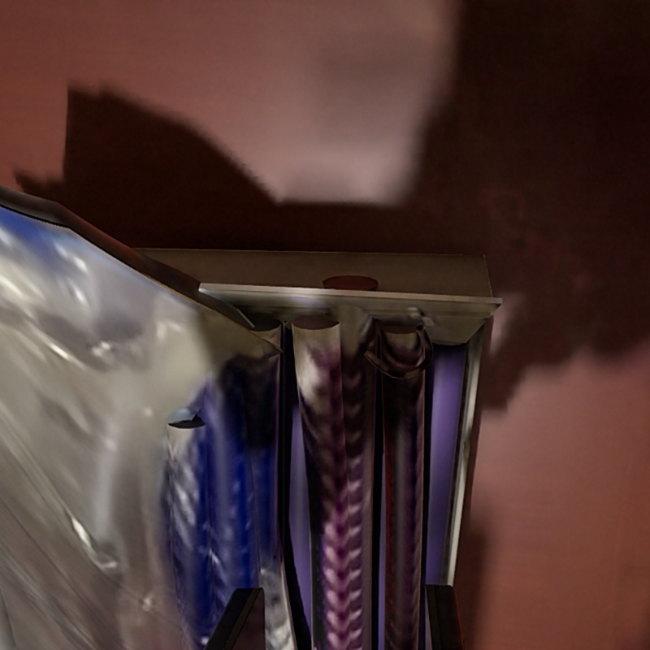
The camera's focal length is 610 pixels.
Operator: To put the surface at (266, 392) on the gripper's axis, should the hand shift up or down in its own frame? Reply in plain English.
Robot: To aim directly at the surface at (266, 392), the end effector must shift, in its own frame, up.
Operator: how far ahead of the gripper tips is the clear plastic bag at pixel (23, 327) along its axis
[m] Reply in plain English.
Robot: For the fingertips to be even with the clear plastic bag at pixel (23, 327), the arm must advance 0.012 m.
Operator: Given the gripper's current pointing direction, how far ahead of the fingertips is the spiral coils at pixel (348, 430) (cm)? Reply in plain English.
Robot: Along the tool axis, the spiral coils at pixel (348, 430) sits beyond the tool tip by 2.4 cm.
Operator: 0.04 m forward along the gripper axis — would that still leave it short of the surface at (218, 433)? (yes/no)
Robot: no
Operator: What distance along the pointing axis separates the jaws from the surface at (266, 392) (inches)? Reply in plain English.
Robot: Moving straight along its axis, the tool tip reaches the level of the surface at (266, 392) after 0.9 in.
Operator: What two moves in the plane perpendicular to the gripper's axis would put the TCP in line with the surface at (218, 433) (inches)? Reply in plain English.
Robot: To line the gripper up with the surface at (218, 433) in its own frame, it should move 1.5 in to the left and 1.7 in up.
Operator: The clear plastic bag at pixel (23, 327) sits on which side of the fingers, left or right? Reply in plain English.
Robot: To grasp the clear plastic bag at pixel (23, 327), the jaws have to slide left.
